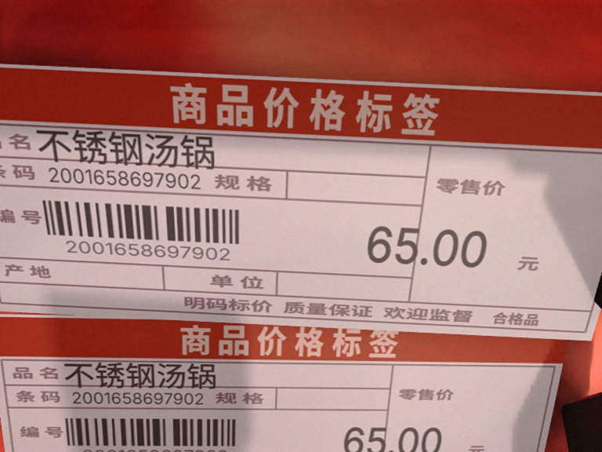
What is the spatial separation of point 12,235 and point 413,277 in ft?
0.195

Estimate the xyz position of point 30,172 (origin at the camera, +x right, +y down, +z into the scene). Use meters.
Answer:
(-0.038, -0.007, 0.082)

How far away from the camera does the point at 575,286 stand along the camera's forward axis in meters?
0.087

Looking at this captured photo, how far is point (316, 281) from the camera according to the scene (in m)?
0.088

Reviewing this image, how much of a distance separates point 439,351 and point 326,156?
4.0 cm

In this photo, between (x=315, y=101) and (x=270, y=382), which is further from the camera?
(x=270, y=382)

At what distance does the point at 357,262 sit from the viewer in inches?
3.40

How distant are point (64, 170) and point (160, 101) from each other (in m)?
0.017

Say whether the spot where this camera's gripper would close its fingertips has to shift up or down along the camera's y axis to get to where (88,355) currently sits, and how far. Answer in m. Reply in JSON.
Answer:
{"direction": "down", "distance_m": 0.021}

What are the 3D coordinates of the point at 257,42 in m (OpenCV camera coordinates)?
(-0.006, -0.025, 0.081)

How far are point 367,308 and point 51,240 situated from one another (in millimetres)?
48

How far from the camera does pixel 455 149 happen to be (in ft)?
0.258

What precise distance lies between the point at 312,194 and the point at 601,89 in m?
0.043

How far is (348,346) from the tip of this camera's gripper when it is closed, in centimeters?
2.3

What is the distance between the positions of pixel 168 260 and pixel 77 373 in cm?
2.6

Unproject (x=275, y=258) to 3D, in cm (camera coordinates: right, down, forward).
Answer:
(-0.4, 0.5, 8.6)

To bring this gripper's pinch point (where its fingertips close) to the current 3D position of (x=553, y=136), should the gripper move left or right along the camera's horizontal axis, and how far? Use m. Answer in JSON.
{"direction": "right", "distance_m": 0.034}

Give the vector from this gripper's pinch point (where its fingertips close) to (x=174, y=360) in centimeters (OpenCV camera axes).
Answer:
(-2.0, 2.2, 0.8)

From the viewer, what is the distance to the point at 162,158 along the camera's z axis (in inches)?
3.16

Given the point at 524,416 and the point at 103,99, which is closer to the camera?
the point at 103,99

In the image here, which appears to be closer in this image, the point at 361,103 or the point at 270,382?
the point at 361,103

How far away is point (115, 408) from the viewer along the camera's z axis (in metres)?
0.097

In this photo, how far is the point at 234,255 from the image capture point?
3.40 inches

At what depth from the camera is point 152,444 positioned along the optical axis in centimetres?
9.9

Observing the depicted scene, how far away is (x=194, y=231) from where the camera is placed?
85 millimetres
